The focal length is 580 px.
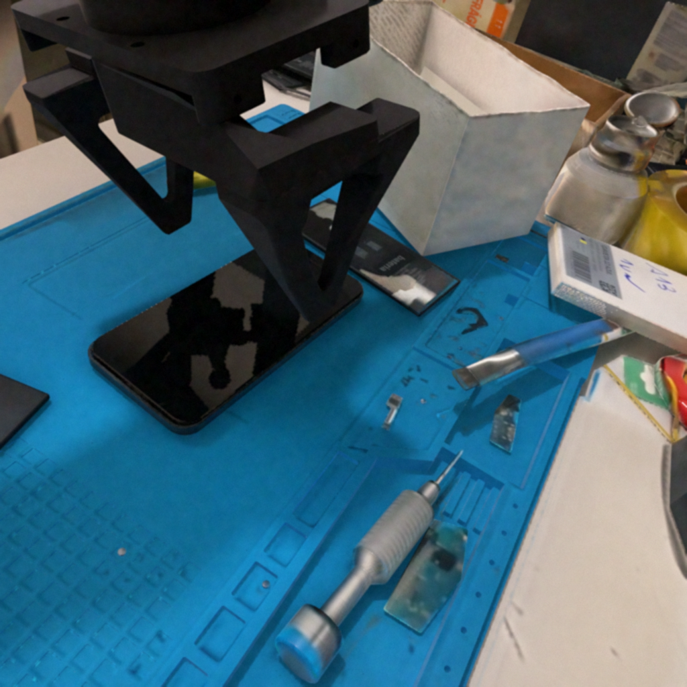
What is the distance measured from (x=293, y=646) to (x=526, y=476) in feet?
0.427

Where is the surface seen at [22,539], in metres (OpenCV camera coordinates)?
(-0.113, 0.069, 0.204)

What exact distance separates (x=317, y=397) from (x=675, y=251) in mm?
277

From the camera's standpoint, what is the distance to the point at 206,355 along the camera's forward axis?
0.877 ft

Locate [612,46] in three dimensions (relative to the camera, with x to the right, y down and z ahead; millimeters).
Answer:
(476, -525, 1023)

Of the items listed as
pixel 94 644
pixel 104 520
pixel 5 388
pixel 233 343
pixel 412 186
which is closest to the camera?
pixel 94 644

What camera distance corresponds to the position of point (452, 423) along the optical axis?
0.875 ft

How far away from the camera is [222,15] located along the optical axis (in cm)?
15.8

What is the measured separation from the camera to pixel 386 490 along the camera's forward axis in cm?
24.5

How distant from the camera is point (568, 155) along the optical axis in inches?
17.96

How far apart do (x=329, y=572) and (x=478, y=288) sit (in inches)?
8.17

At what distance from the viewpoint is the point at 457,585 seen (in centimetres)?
22.0

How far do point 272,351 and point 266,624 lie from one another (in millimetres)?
122

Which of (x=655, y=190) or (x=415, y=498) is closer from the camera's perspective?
(x=415, y=498)

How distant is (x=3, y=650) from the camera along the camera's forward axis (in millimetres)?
179

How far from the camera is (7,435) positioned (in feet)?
0.737

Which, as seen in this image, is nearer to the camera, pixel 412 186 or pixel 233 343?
pixel 233 343
